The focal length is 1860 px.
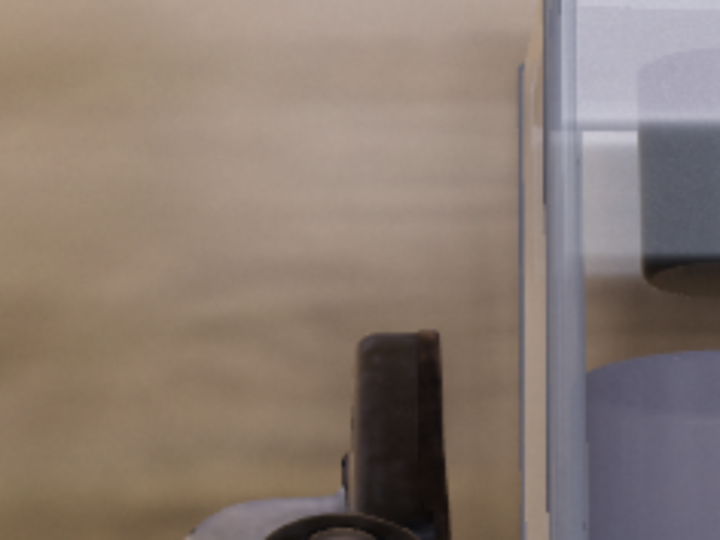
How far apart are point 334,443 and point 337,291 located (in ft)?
0.05

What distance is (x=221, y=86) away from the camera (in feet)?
0.67

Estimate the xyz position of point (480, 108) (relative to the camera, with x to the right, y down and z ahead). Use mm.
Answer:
(13, -18, 202)

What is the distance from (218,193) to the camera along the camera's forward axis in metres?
0.20

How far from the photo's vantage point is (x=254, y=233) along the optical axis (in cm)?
19.9

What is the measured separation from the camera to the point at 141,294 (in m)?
0.20

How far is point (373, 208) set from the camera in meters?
0.20

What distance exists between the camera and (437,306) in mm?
196

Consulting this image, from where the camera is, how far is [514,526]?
0.19 meters

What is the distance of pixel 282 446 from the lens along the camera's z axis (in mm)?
193

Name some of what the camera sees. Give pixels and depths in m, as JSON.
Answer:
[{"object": "small gray dispenser", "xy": [700, 160], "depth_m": 0.163}]

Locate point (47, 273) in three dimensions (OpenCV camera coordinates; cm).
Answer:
(-3.3, 0.0, 19.8)
